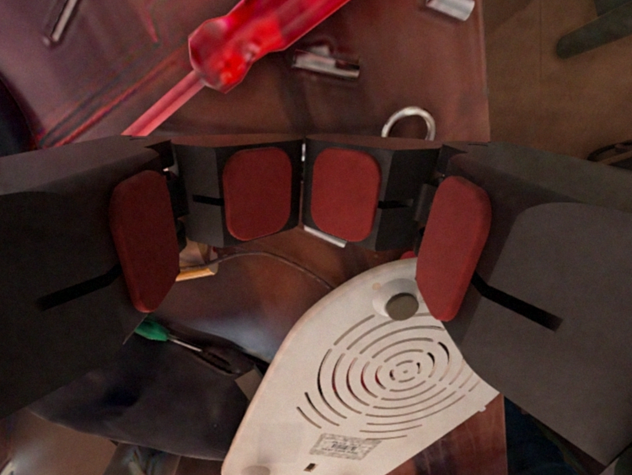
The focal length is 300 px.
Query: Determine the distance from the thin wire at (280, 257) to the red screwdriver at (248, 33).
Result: Roughly 109 millimeters.
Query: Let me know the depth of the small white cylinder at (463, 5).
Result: Roughly 139 millimeters.
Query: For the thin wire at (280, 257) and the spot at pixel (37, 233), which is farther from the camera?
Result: The thin wire at (280, 257).
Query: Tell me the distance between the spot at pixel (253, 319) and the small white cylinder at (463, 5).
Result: Roughly 196 millimeters.
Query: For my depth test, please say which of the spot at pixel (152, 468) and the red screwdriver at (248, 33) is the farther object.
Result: The spot at pixel (152, 468).
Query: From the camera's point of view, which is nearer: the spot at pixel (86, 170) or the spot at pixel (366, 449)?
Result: The spot at pixel (86, 170).
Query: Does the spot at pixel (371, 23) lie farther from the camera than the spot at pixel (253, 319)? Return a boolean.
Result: False
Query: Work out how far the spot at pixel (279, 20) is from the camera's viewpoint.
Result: Roughly 117 millimeters.
